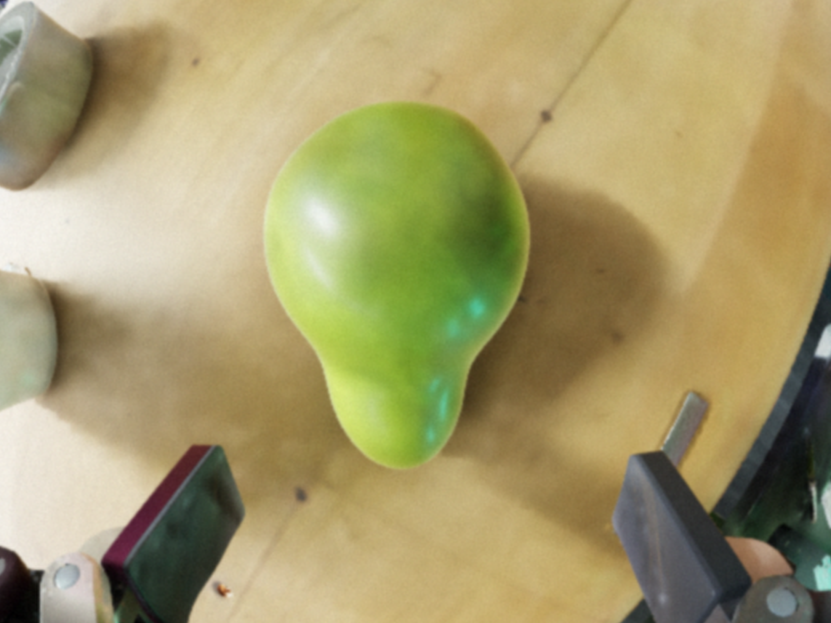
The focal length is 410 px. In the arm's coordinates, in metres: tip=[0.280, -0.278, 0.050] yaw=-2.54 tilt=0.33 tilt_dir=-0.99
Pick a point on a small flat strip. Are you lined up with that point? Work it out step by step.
Small flat strip: pixel (694, 412)
Going straight down, the gripper lands at: (426, 443)
Error right in the image ~ 0.094 m
Error up in the image ~ -0.003 m
Image right, in the arm's axes = (cos(yaw), sin(yaw)) = (cos(-2.54), sin(-2.54)) = (-0.824, -0.566)
Image up, in the arm's axes = (-sin(yaw), cos(yaw)) = (0.566, -0.824)
Move = error right * image right + error up * image up = 0.094 * (-0.824, -0.566) + (-0.003) * (0.566, -0.824) = (-0.079, -0.051) m
Target = tip + move = (0.280, -0.278) + (-0.079, -0.051) = (0.201, -0.329) m
Distance to move = sqrt((-0.079)**2 + (-0.051)**2) = 0.094 m
Lined up (within 0.02 m)? 0.094 >= 0.02, so no
